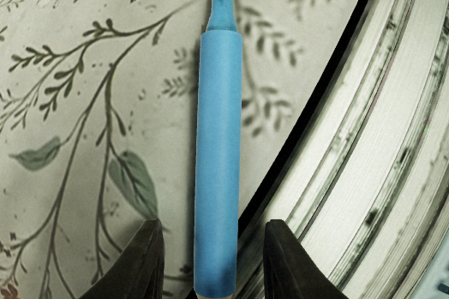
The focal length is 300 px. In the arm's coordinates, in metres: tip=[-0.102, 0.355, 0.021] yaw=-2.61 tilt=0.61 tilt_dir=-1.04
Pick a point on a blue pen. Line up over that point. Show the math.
Blue pen: at (226, 92)
Where the gripper would land: (214, 231)
Gap right in the picture ≈ 0.003 m
Gap up in the picture ≈ 0.050 m
Picture right, in the arm's axes = (cos(yaw), sin(yaw)) = (cos(-2.61), sin(-2.61)) = (-0.862, -0.507)
Picture up, in the arm's axes = (-sin(yaw), cos(yaw)) = (0.507, -0.862)
Move = gap right × picture right + gap up × picture up = 0.003 × (-0.862, -0.507) + 0.050 × (0.507, -0.862) = (0.023, -0.045) m
New position = tip + move = (-0.102, 0.355) + (0.023, -0.045) = (-0.079, 0.310) m
Distance to move = √(0.023² + (-0.045)²) = 0.051 m
Lined up to begin with (within 0.02 m)? 0.051 ≥ 0.02, so no
